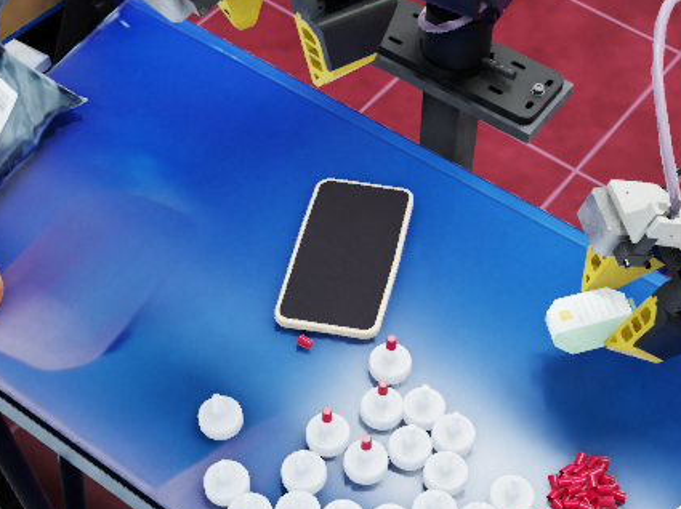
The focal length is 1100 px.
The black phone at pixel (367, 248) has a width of 86 mm.
